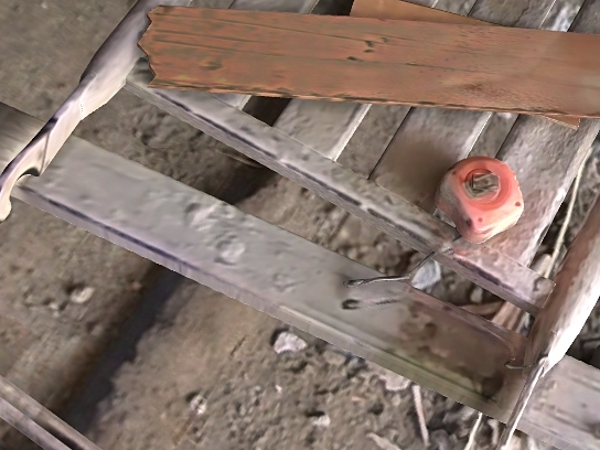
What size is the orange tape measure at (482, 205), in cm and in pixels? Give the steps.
True span ≈ 7.5 cm
Edges: (462, 159), (495, 233)
Apparent span = √((495 − 462)² + (233 − 159)²) = 81 px
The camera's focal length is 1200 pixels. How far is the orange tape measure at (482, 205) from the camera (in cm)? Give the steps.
Distance = focal length × true span / apparent span = 1200 × 7.5 / 81 = 111.1 cm
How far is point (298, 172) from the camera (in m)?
1.139
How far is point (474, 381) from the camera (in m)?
1.087
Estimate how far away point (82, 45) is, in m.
2.276
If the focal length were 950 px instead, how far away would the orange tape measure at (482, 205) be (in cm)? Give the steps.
Distance = focal length × true span / apparent span = 950 × 7.5 / 81 = 88.0 cm
